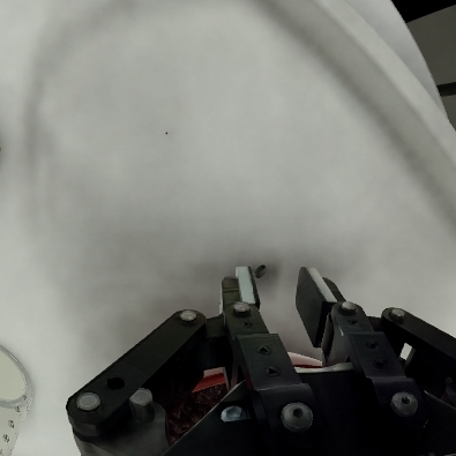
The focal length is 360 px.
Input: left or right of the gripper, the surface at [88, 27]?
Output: left
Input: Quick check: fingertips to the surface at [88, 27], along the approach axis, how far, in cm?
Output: 1.7cm
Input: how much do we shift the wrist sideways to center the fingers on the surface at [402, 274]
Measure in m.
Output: 0.081m right
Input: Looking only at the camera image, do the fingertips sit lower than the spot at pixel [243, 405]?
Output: no
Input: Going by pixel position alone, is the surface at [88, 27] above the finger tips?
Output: yes
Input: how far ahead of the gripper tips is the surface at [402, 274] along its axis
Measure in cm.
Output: 1.9cm
